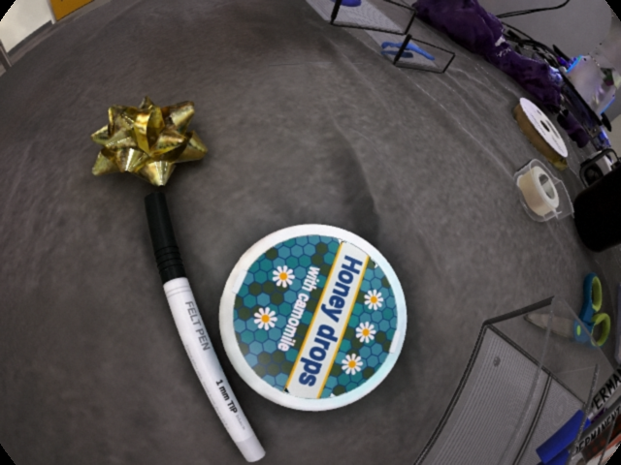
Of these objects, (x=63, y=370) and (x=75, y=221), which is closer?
(x=63, y=370)

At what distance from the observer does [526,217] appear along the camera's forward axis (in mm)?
172

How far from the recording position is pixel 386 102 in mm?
184

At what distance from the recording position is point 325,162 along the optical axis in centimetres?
14.9

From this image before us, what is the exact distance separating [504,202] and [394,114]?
0.117 meters

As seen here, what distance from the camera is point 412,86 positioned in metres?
0.192

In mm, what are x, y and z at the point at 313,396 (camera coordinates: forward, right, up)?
(84, 1, -62)

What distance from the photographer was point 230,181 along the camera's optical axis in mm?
134

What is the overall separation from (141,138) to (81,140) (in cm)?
8.3

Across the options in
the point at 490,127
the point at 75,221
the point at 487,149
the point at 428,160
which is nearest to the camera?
the point at 75,221

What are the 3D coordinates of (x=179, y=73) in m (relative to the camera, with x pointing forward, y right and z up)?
(0.162, -0.105, 0.128)

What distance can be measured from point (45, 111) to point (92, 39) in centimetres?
14.3

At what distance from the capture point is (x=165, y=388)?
9.0cm

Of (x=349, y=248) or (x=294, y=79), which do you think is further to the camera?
(x=294, y=79)

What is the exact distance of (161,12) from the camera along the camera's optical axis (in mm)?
207

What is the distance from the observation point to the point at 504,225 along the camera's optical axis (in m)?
0.162

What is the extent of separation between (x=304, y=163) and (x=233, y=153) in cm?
4.2
